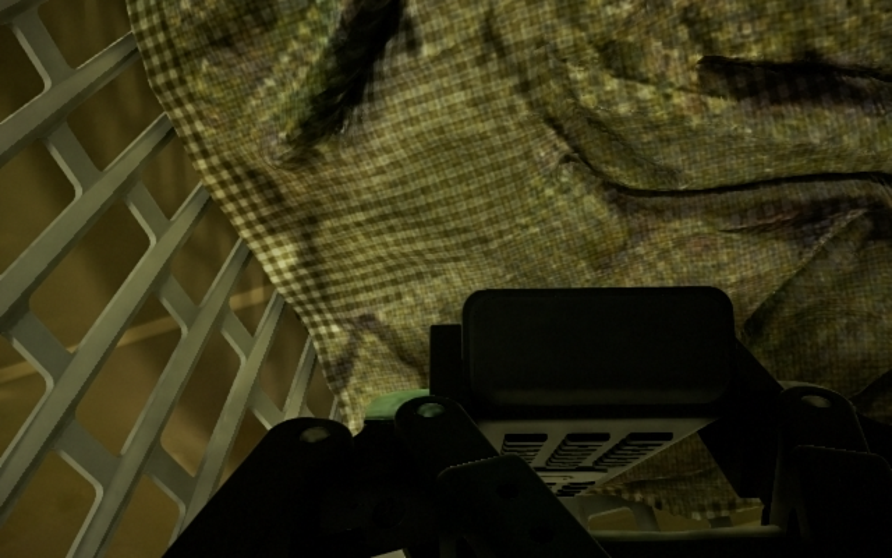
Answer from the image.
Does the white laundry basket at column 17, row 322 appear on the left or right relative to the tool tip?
left
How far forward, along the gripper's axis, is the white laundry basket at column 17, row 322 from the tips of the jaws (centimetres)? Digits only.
4.2
